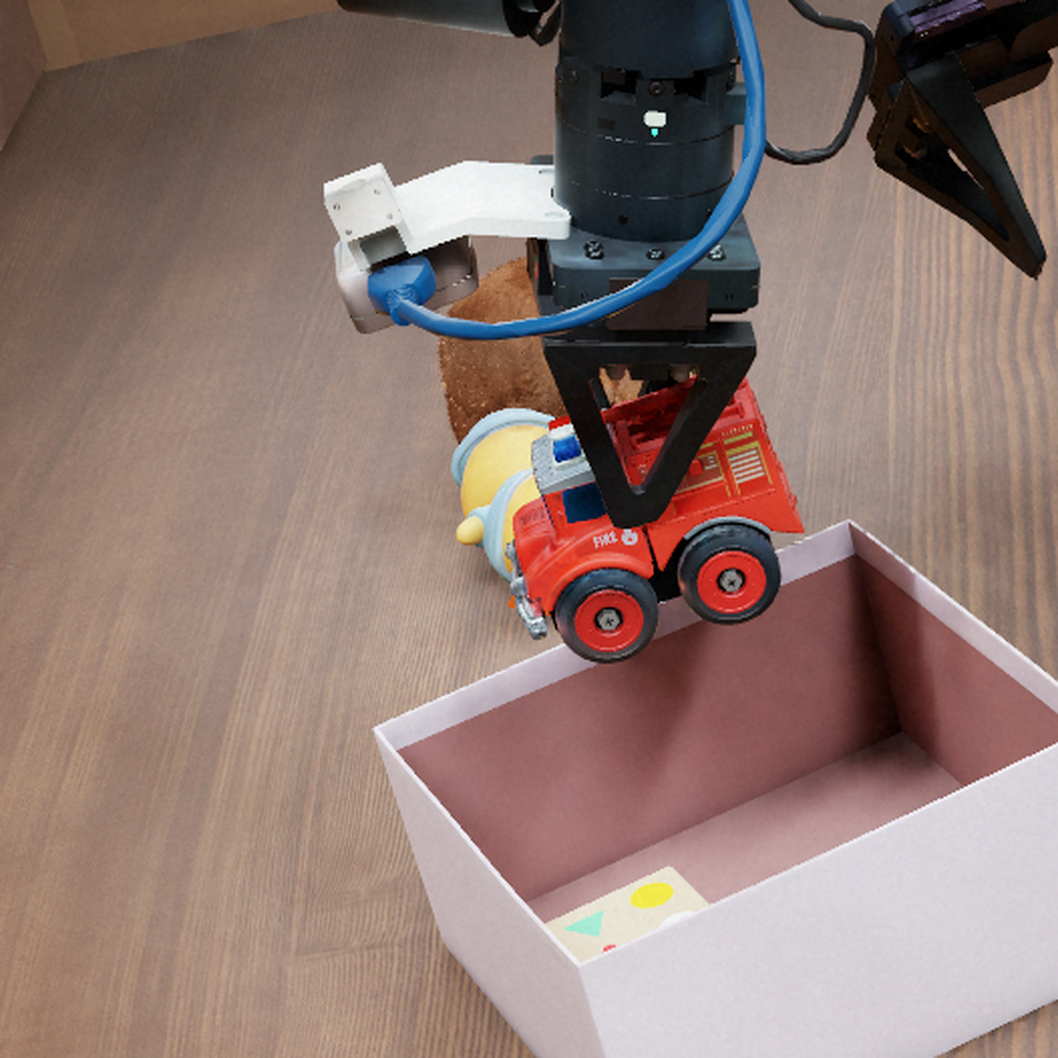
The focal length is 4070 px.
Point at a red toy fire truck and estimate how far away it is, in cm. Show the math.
Location: (580, 546)
Endpoints: (507, 558), (792, 492)
Size in the image = √((792 − 507)² + (558 − 492)²) = 293 px
True size ≈ 9.9 cm
Depth = focal length × true size / size in the image = 4070 × 9.9 / 293 = 137.5 cm
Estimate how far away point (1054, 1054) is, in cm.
130.3
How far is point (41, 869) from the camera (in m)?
1.561
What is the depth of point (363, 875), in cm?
149.9
